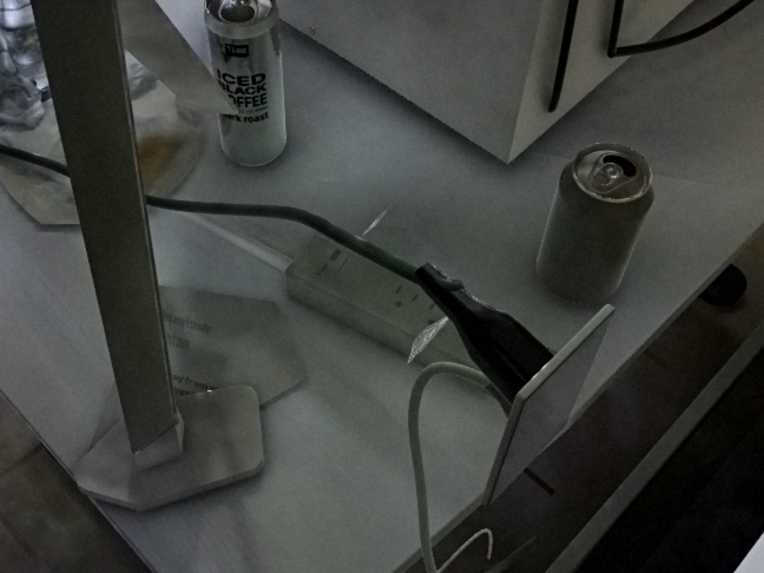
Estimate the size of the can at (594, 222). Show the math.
Physical size: about 12.6 cm
Edge pixels: (568, 301), (621, 144)
Size in pixels = sqrt((621 - 568)^2 + (301 - 144)^2) = 166 px
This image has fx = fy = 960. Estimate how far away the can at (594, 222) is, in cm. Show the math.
Depth = focal length * physical size / size in pixels = 960 * 12.6 / 166 = 72.9 cm
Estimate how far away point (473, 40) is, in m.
0.754
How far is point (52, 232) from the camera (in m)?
0.799
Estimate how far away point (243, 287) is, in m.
0.764
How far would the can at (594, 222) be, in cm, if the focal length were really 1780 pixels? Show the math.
Depth = focal length * physical size / size in pixels = 1780 * 12.6 / 166 = 135.1 cm
